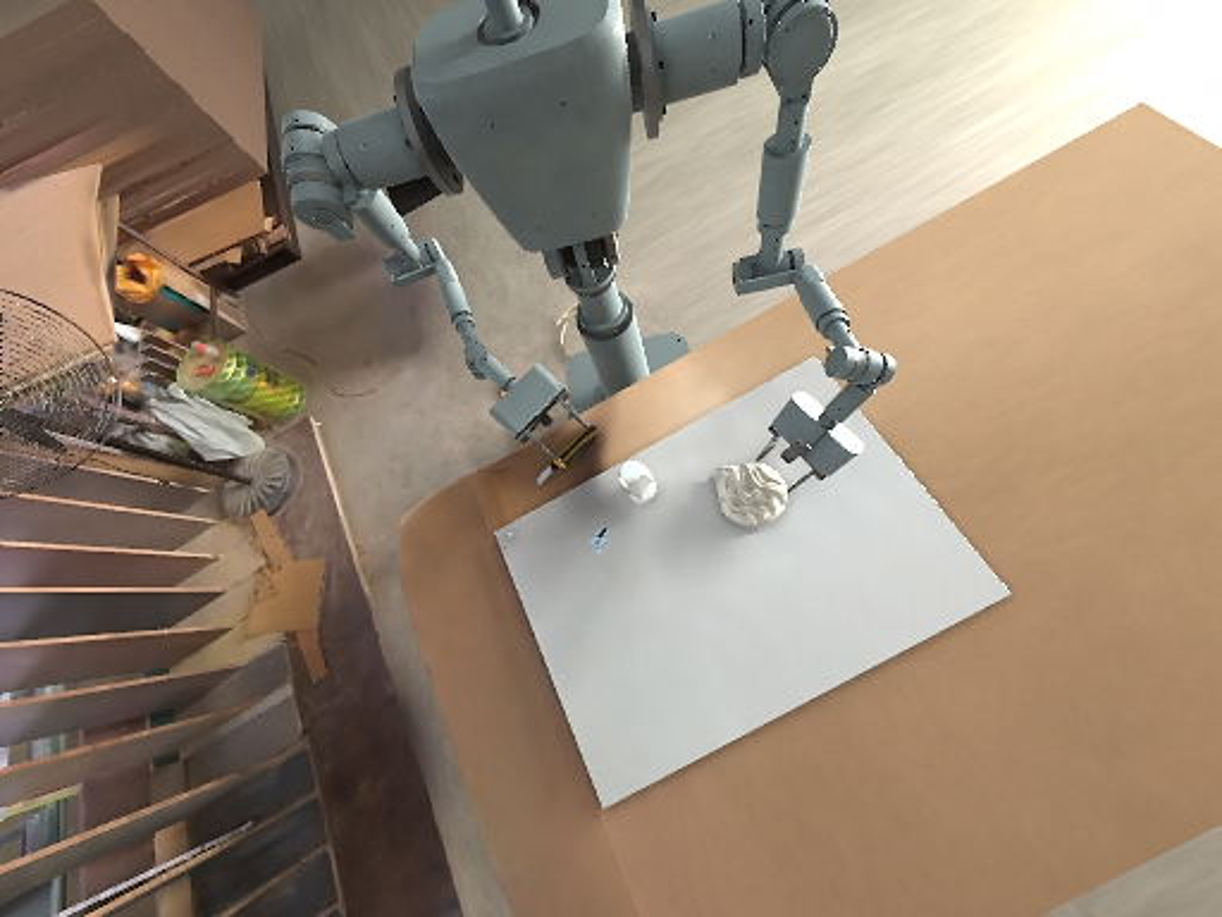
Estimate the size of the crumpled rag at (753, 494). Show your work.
Real size ≈ 14.4 cm
Endpoints: (718, 494), (787, 494)
Apparent size = 787 - 718 = 69 px
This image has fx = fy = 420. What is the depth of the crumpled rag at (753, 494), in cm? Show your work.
Distance from the camera = focal length * real size / apparent size = 420 * 14.4 / 69 = 87.7 cm
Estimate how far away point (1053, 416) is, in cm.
90.4
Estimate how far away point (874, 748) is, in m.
0.79
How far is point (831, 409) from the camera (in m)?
0.76
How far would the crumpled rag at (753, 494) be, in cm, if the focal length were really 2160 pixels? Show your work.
Distance from the camera = focal length * real size / apparent size = 2160 * 14.4 / 69 = 450.8 cm
